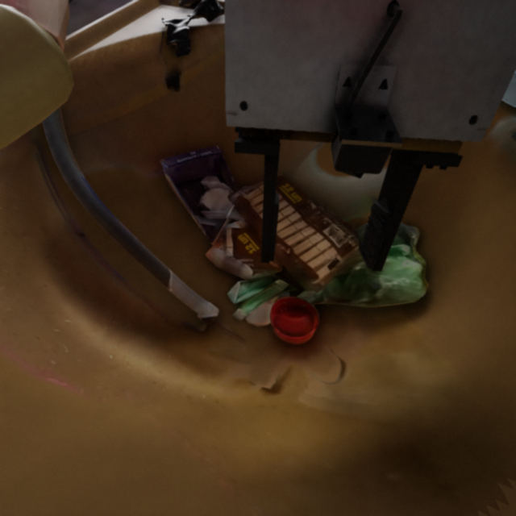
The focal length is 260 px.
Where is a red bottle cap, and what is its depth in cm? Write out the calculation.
Location: (287, 316)
Edge pixels: (271, 308), (315, 330)
Size in the image = sqrt((315 - 271)**2 + (330 - 308)**2) = 49 px
Real size ~ 5.1 cm
Distance from the camera = focal length * real size / size in the image = 260 * 5.1 / 49 = 27.1 cm
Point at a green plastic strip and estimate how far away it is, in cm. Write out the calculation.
Location: (255, 303)
Edge pixels: (233, 316), (284, 282)
Size in the image = sqrt((284 - 233)**2 + (316 - 282)**2) = 61 px
Real size ~ 7.0 cm
Distance from the camera = focal length * real size / size in the image = 260 * 7.0 / 61 = 29.8 cm
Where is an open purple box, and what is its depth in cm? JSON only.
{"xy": [211, 160], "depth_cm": 33.9}
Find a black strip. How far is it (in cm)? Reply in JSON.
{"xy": [177, 28], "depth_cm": 28.2}
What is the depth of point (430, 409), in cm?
14.4
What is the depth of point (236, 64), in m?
0.129
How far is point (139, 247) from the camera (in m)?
0.247
